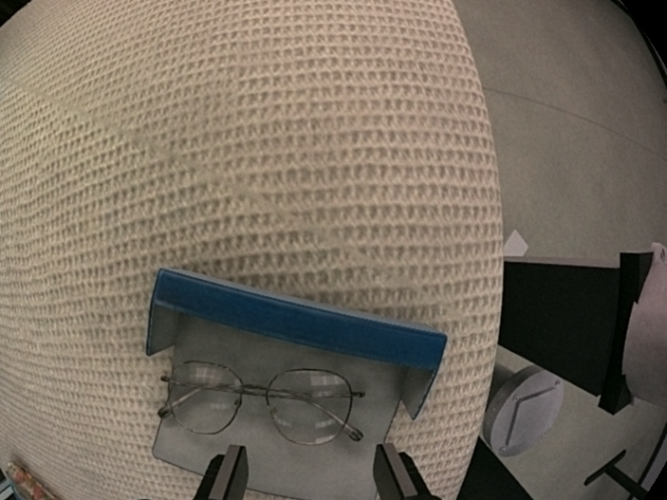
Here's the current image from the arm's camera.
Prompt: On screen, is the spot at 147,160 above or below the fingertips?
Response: above

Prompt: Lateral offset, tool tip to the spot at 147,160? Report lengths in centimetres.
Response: 11.2 centimetres to the left

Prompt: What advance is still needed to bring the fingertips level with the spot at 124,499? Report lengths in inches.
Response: 2.8 inches

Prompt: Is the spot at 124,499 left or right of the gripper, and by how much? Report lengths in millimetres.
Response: 192 millimetres to the left

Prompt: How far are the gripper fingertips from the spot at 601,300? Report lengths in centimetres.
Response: 32.1 centimetres

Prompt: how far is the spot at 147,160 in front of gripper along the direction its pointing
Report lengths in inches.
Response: 2.8 inches

